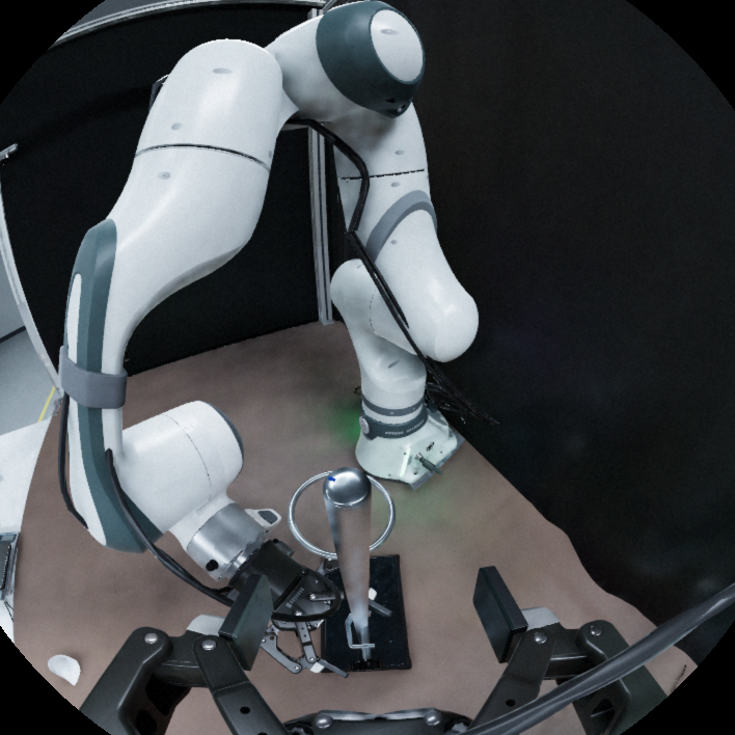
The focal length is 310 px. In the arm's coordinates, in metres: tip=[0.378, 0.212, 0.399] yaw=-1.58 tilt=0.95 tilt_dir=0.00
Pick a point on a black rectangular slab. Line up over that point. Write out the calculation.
Black rectangular slab: pixel (348, 649)
Where the gripper would land: (368, 639)
Gap right in the picture: about -0.030 m
Gap up in the picture: about -0.017 m
Picture right, in the arm's axes = (cos(yaw), sin(yaw)) = (cos(-1.58), sin(-1.58)) = (-0.009, -1.000)
Picture up, in the arm's axes = (-sin(yaw), cos(yaw)) = (1.000, -0.009)
Move = gap right * picture right + gap up * picture up = -0.030 * (-0.009, -1.000) + (-0.017) * (1.000, -0.009) = (-0.017, 0.030) m
New position = tip + move = (0.378, 0.212) + (-0.017, 0.030) = (0.361, 0.242) m
Distance to move = sqrt((-0.017)^2 + 0.030^2) = 0.034 m
Lined up before moving (within 0.02 m)? 0.034 >= 0.02, so no
